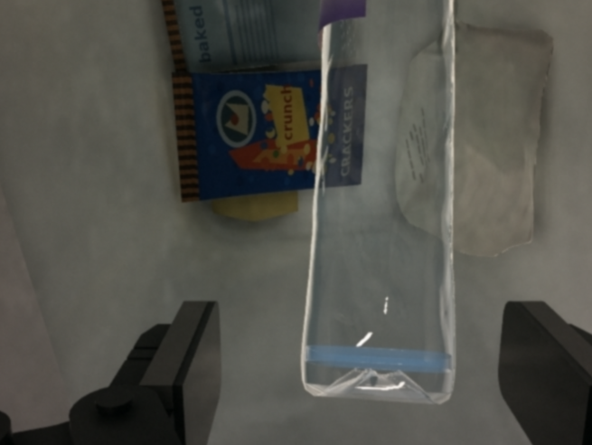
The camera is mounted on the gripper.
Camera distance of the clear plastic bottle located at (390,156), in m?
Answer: Around 0.22m
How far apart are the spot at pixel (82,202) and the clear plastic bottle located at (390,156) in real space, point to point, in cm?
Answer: Around 11cm
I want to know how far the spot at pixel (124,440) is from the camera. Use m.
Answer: Around 0.08m
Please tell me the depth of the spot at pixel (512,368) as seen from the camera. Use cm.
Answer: Around 12cm
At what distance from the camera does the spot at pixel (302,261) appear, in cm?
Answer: Around 34cm
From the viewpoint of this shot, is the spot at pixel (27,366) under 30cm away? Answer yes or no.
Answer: Yes
